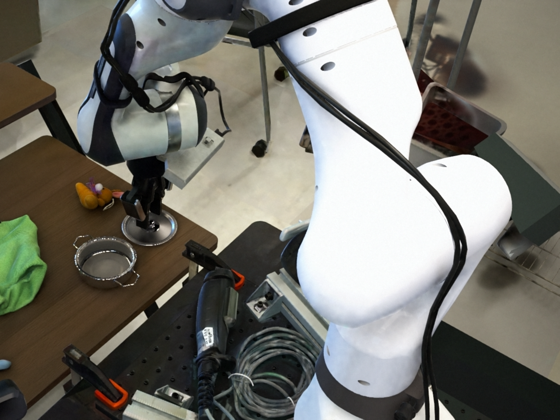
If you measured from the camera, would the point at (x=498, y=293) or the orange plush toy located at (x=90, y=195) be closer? The orange plush toy located at (x=90, y=195)
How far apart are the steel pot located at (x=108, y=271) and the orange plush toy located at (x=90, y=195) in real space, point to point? Around 16 centimetres
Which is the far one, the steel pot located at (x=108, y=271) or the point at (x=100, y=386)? The steel pot located at (x=108, y=271)
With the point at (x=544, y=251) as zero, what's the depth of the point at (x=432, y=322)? Around -175 centimetres
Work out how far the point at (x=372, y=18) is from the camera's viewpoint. Around 67 centimetres
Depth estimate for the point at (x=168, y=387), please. Around 102 centimetres
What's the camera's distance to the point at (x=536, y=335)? Around 223 centimetres
